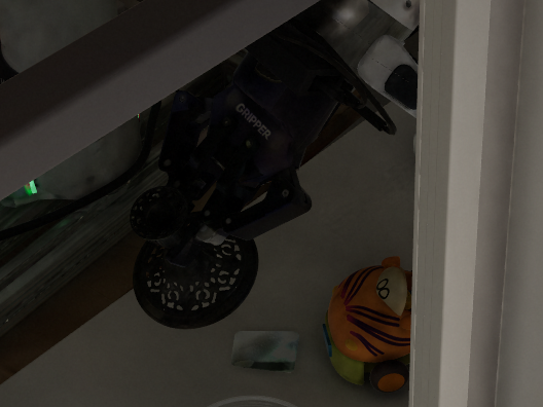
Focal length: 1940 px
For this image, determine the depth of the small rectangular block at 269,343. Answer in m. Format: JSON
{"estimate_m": 1.49}

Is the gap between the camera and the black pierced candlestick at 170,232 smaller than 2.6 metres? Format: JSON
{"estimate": true}

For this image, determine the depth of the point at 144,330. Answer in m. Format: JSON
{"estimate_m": 1.50}

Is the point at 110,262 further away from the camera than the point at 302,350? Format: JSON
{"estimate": true}

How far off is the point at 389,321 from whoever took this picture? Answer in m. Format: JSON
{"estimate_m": 1.43}

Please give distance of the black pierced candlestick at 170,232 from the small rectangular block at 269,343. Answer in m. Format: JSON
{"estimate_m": 0.19}

